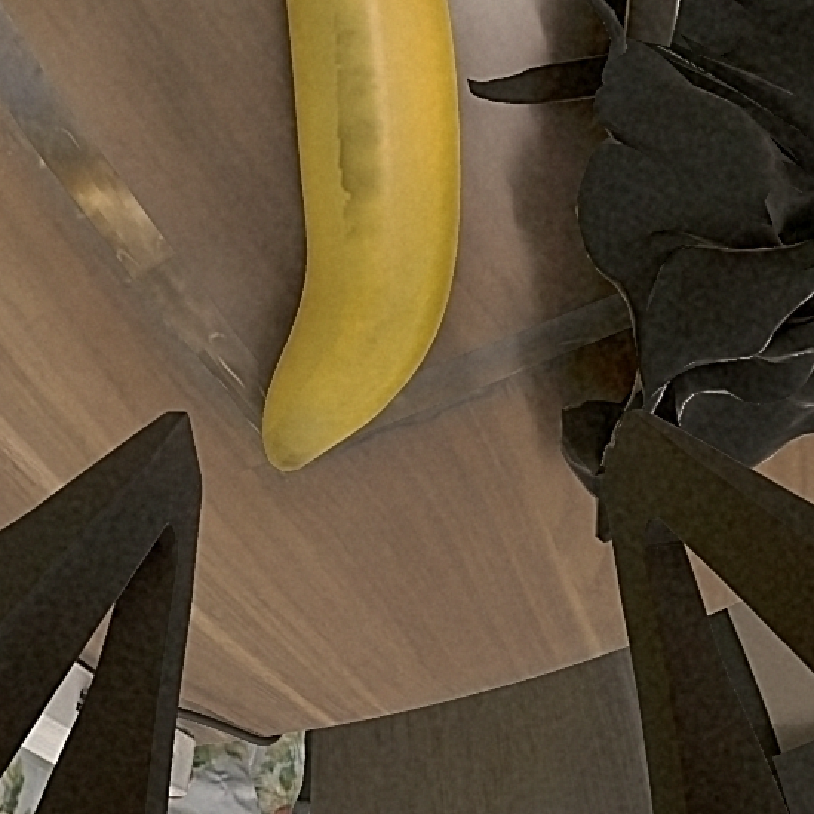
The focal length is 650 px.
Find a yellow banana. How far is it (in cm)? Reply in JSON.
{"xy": [368, 119], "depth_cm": 13.1}
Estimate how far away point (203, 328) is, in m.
0.200
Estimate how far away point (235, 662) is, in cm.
31.9
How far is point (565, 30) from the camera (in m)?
0.147
